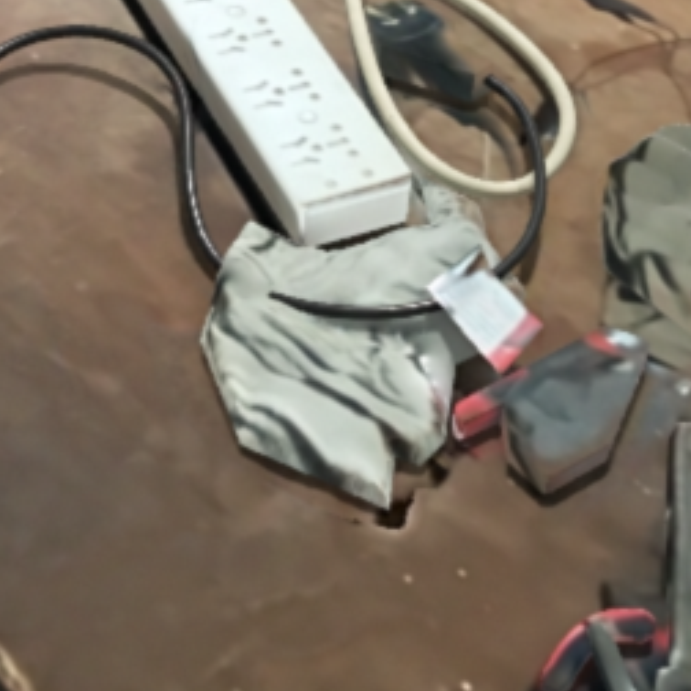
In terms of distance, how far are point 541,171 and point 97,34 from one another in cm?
23.9

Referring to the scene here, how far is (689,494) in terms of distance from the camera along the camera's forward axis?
70.9 centimetres

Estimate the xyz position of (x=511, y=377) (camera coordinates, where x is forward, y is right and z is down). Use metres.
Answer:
(0.737, 0.074, 0.014)

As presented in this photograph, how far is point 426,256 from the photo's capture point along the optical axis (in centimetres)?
78.1

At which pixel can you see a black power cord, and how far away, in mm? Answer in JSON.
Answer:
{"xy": [429, 34], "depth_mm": 878}

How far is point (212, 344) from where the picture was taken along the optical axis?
743 millimetres

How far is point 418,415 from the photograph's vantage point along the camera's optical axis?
72.1 centimetres

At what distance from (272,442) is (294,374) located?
0.04 metres

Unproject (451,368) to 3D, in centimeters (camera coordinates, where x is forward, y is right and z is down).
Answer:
(74.4, 4.7, 1.0)

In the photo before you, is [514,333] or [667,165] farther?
[667,165]

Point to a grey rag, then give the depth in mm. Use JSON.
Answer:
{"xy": [292, 409], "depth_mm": 710}

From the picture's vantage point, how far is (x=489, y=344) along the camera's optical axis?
73.2cm

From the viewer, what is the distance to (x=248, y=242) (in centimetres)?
78.1

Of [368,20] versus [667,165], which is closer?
[667,165]

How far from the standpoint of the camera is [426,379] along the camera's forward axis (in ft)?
2.40

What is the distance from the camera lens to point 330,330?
750 millimetres

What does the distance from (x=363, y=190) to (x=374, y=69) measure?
91 mm

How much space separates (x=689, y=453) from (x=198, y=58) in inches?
12.67

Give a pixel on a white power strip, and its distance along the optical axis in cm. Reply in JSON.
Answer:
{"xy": [283, 132], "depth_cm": 80.8}
